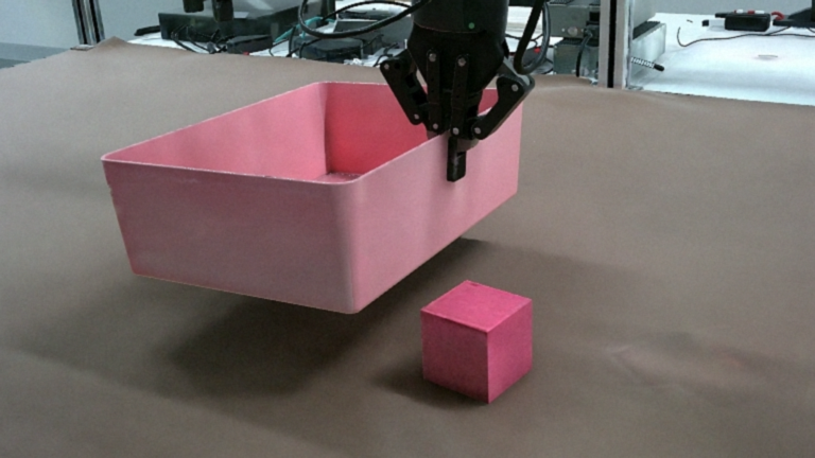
Input: Could you tell me the width of the pink cube located at x=491, y=323?
Output: roughly 8.3 centimetres
Input: How far apart are the pink cube located at x=491, y=323 and the pink box located at x=228, y=222 in real space, point to point?
Output: roughly 20.9 centimetres
